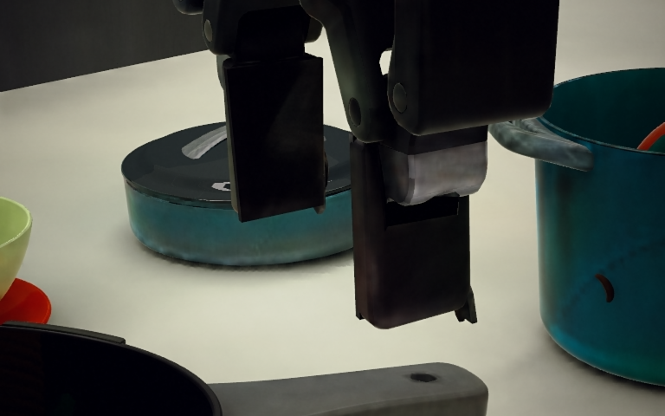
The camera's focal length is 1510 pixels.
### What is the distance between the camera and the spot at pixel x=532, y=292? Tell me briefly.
About 57.4 cm from the camera.

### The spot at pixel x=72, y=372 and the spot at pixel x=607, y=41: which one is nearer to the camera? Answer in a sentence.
The spot at pixel x=72, y=372 is closest.

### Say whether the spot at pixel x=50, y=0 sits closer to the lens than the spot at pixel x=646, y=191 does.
Nope

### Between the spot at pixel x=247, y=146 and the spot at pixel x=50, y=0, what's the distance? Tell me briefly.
Roughly 117.8 cm in a straight line.

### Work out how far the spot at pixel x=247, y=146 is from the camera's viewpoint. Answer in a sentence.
I'd say 35.0 cm.

